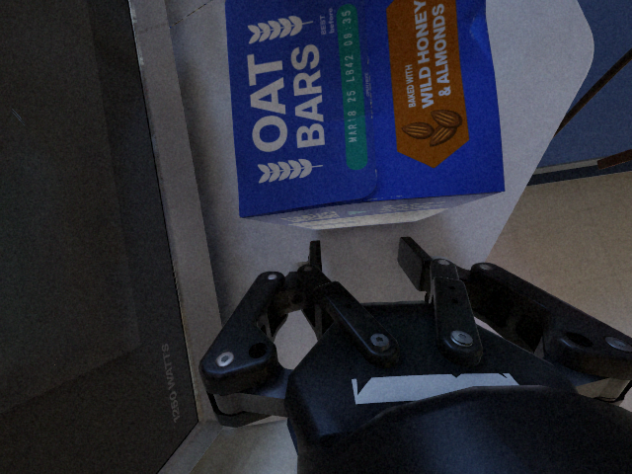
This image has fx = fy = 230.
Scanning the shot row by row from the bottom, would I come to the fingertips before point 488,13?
Yes.
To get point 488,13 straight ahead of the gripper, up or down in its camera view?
Up.
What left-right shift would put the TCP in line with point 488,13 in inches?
4.6 inches to the right.
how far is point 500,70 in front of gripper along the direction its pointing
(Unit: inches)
2.9 inches.
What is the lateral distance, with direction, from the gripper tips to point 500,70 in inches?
4.9 inches to the right.
